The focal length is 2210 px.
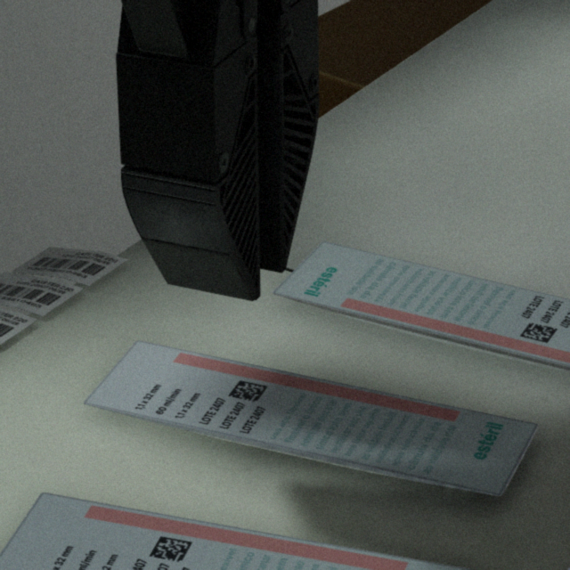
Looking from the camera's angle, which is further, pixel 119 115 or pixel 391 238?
pixel 391 238

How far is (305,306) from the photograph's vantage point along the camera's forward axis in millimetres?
690

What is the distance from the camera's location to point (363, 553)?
56.7 cm

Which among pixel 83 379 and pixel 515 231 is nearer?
pixel 83 379

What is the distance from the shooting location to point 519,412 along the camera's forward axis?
638 mm

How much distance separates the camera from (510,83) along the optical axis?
832 millimetres

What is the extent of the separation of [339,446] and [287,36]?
119 millimetres

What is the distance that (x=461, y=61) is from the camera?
84.9 cm

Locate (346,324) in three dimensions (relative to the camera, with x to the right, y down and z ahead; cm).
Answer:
(1.9, 1.2, 68.1)

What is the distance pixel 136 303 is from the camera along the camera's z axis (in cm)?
69.3

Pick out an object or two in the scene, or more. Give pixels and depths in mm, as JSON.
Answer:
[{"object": "flat rectangular medical packet", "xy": [384, 428], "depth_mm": 616}, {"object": "white barcode label", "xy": [86, 272], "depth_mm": 706}]

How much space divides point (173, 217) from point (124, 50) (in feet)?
0.147

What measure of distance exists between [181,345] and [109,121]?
1852 millimetres

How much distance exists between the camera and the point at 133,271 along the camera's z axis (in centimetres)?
71.0

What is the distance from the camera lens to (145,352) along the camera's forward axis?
651mm

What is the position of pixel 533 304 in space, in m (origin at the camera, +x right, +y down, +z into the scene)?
(0.076, 0.006, 0.674)

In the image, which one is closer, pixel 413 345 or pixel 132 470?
pixel 132 470

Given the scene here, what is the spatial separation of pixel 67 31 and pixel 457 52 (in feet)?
5.466
